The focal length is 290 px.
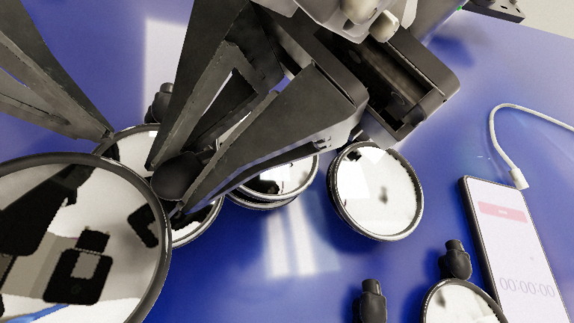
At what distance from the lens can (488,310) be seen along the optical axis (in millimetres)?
222

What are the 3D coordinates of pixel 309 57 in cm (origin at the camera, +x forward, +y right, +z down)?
(9.0, 0.7, -3.2)

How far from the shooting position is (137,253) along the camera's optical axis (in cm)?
10.9

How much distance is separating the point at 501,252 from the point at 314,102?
27.1 cm

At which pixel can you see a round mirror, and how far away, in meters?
(366, 189), 0.220 meters

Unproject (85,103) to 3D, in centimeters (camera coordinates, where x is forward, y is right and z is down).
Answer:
(11.2, -7.8, -2.2)

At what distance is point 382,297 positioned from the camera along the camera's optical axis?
0.19m

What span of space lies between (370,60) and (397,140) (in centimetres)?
2.9

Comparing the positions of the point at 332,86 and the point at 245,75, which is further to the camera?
the point at 245,75

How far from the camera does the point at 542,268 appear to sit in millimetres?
266

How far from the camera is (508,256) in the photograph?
0.854 feet

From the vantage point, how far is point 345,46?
3.83 inches

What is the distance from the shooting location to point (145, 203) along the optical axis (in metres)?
0.12

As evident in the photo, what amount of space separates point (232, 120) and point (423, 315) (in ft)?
0.61

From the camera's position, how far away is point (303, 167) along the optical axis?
21.5 centimetres

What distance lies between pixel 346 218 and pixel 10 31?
191 millimetres

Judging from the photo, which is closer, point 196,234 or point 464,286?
point 196,234

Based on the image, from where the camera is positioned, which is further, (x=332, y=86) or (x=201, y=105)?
(x=201, y=105)

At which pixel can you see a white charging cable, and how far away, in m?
(501, 153), 0.335 m
